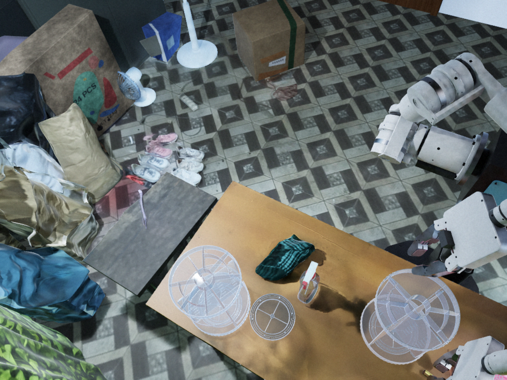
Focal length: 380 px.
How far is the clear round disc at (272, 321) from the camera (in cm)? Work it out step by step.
Physical span ≈ 16.5 cm
Endpoints: (272, 293), (272, 340)
Span in pixels = 340 - 293 = 47 px
Distance from the camera = focal length × physical span / span in pixels = 380 × 16.5 / 47 = 133.4 cm
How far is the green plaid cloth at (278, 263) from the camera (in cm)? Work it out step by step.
Physical span ≈ 21.1 cm
Endpoints: (264, 278), (302, 240)
Span in pixels = √((302 - 264)² + (278 - 240)²) = 54 px
Distance from the camera = focal length × physical span / span in pixels = 380 × 21.1 / 54 = 148.5 cm
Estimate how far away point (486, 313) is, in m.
1.350
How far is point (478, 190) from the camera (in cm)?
116.8
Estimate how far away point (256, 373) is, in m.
1.311
